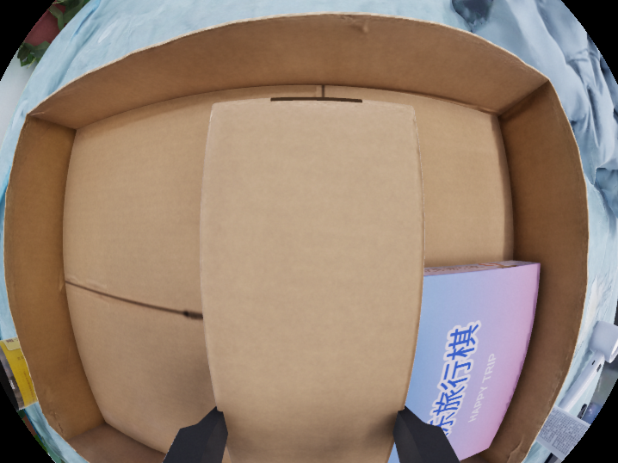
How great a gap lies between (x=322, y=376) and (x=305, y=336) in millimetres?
18

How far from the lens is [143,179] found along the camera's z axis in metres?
0.148

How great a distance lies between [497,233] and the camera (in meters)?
0.147

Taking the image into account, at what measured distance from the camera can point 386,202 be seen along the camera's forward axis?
74 millimetres

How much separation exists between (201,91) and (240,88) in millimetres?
31

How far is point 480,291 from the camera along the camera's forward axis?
0.369ft

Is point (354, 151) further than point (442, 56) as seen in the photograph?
No

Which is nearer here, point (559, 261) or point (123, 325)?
point (559, 261)

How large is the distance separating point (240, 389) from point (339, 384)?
3.7 centimetres

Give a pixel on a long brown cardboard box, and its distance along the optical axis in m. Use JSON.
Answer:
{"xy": [353, 240], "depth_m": 0.074}

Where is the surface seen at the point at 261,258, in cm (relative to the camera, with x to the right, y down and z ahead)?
(-1.5, 0.9, 7.4)

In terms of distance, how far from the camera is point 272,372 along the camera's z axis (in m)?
0.073

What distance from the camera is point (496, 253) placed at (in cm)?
14.6

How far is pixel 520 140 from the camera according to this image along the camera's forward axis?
129 millimetres

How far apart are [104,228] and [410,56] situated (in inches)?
10.28

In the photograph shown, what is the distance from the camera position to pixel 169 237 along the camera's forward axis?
0.146 meters

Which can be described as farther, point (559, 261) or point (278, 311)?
point (559, 261)

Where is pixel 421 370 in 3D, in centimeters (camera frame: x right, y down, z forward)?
(6.6, 8.1, 11.1)
